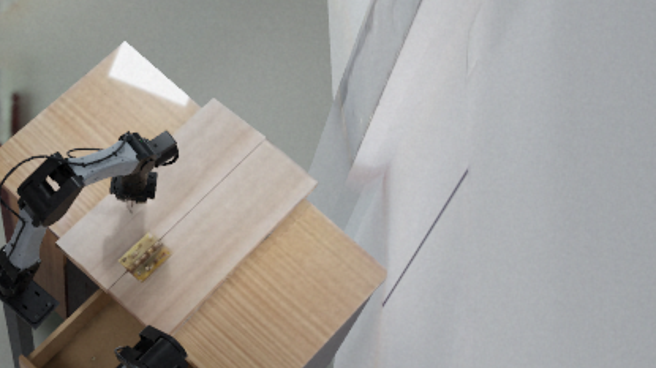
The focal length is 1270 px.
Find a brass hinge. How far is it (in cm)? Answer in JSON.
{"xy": [149, 262], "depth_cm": 291.6}
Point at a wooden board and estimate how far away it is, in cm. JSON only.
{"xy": [199, 269], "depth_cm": 292.8}
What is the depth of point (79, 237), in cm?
292.6
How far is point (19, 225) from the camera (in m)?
2.629
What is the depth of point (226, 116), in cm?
311.0
